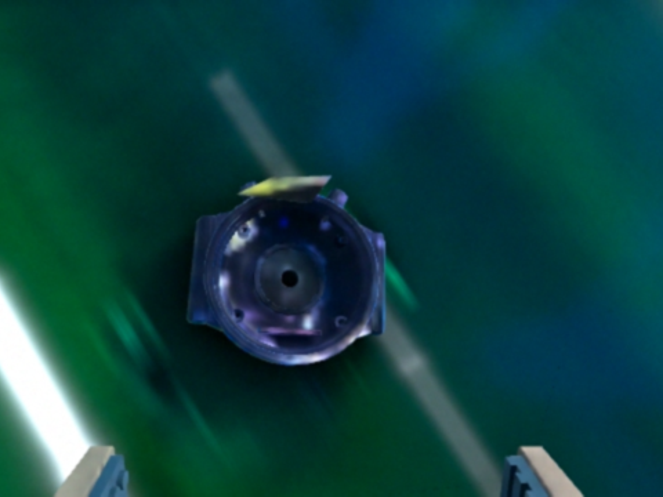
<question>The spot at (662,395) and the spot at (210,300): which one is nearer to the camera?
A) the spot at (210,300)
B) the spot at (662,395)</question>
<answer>A</answer>
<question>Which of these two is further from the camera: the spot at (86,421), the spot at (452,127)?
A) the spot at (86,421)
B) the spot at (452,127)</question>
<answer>B</answer>
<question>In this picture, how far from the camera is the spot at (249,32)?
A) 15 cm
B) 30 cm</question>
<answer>A</answer>
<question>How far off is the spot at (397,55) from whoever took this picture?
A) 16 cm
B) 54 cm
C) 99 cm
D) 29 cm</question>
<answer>A</answer>
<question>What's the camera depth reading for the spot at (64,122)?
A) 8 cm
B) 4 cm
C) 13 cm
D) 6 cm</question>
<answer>C</answer>
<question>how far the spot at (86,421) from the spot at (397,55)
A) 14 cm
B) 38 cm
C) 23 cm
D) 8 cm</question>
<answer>A</answer>
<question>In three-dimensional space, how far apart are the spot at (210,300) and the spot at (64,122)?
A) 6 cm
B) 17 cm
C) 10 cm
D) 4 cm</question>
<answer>A</answer>
